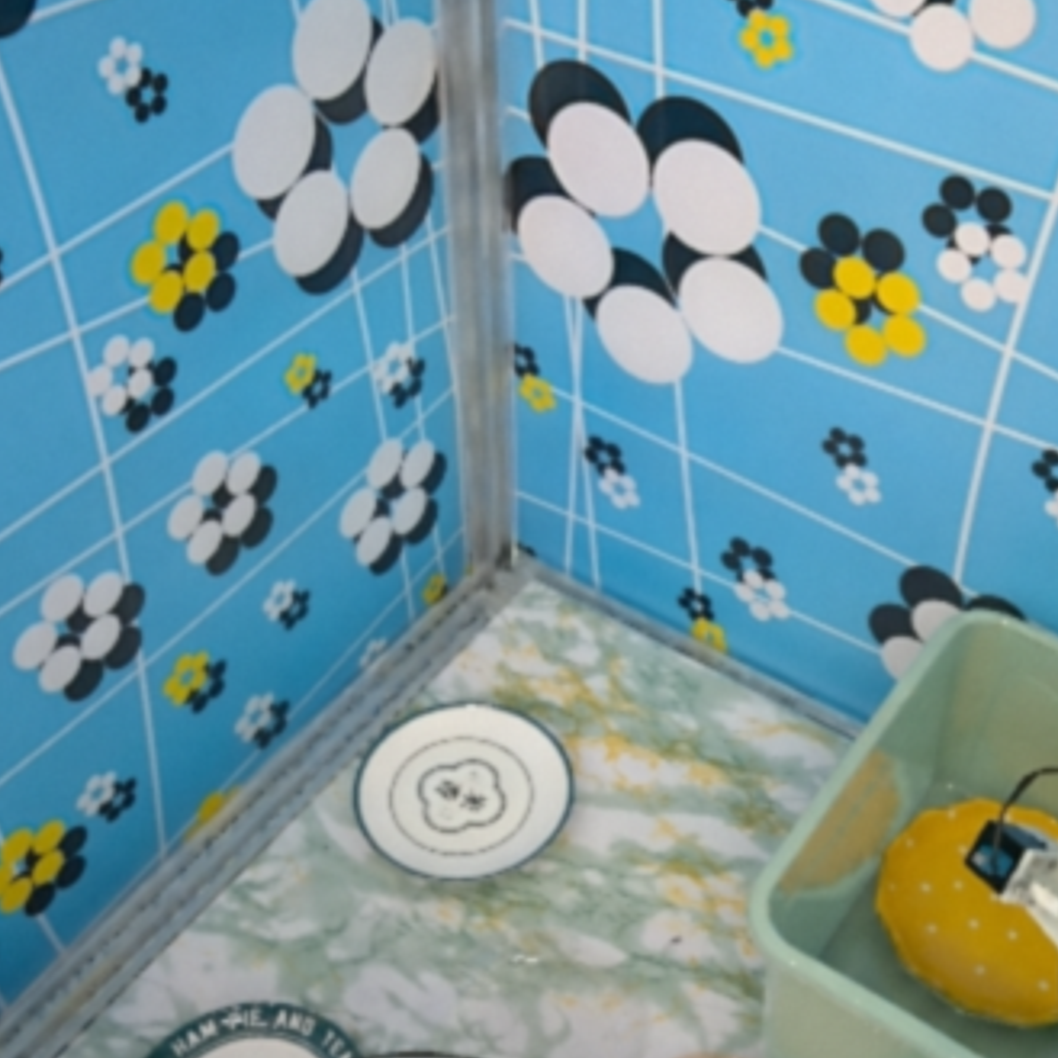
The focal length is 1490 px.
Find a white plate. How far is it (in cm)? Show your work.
Location: (422, 792)
Opposite edges: (353, 792), (575, 792)
Span in pixels = 575 - 353 = 222 px
True span ≈ 18.2 cm
Distance from the camera = focal length * true span / span in pixels = 1490 * 18.2 / 222 = 122.2 cm
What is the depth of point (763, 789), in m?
1.256
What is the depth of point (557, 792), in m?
1.230
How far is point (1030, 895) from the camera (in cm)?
78.4
